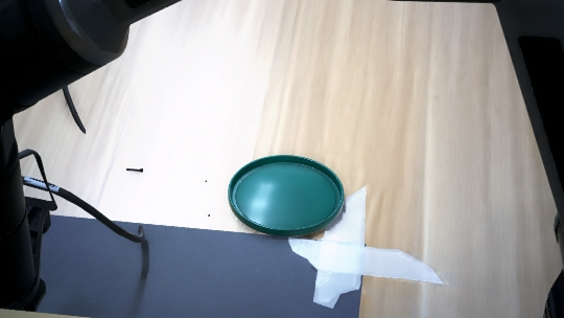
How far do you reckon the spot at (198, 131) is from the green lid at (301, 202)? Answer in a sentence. Taking depth into account, the spot at (198, 131) and the green lid at (301, 202) are 0.122 m apart.
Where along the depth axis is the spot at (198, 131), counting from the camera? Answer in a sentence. The picture puts the spot at (198, 131) at a depth of 1.043 m.
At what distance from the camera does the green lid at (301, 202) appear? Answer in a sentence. In camera coordinates, the green lid at (301, 202) has a depth of 0.972 m.
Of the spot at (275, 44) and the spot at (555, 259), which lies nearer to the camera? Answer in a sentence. In this photo, of the spot at (275, 44) and the spot at (555, 259), the one closer to the camera is the spot at (555, 259).
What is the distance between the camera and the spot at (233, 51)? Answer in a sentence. The spot at (233, 51) is at a depth of 1.129 m.
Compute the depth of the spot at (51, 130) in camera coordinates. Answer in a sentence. In camera coordinates, the spot at (51, 130) has a depth of 1.039 m.
